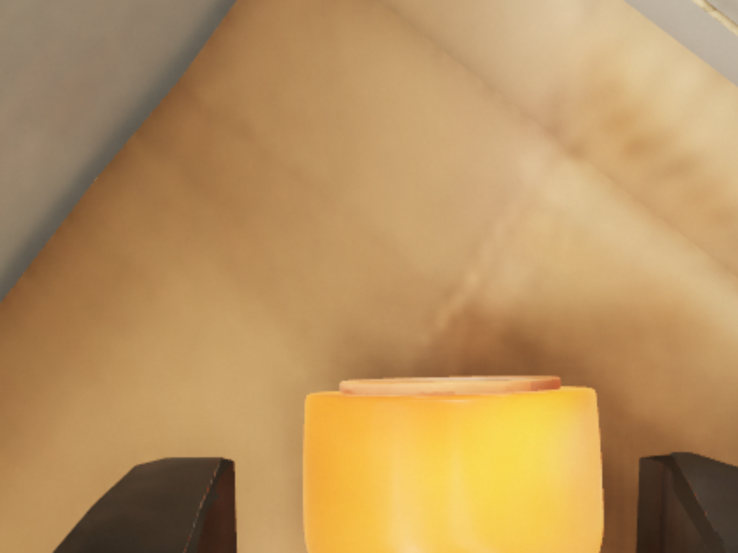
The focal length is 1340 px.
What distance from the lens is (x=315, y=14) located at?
0.187 meters

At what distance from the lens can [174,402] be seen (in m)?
0.190

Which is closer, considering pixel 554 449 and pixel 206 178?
pixel 554 449

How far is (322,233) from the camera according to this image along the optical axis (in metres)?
0.190

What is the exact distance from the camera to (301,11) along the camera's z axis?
0.187 metres

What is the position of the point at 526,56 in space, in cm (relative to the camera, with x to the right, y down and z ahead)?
(2.0, -2.8, 17.2)

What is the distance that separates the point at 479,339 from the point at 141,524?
0.064 meters

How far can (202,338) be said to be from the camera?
0.190 m

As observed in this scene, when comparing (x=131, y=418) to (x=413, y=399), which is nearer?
(x=413, y=399)

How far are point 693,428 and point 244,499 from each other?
2.48 inches

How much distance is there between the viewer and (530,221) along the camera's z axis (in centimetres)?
18.5

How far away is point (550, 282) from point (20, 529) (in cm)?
8.2

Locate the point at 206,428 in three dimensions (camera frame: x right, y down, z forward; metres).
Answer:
(-0.023, 0.021, 0.190)

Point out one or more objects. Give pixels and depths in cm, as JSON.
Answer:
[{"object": "orange toy", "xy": [498, 519], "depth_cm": 14.7}]

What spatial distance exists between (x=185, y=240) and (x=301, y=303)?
1.9 cm

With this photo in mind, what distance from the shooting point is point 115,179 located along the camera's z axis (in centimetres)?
19.1

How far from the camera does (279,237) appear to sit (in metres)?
0.190

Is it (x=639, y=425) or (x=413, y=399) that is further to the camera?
(x=639, y=425)
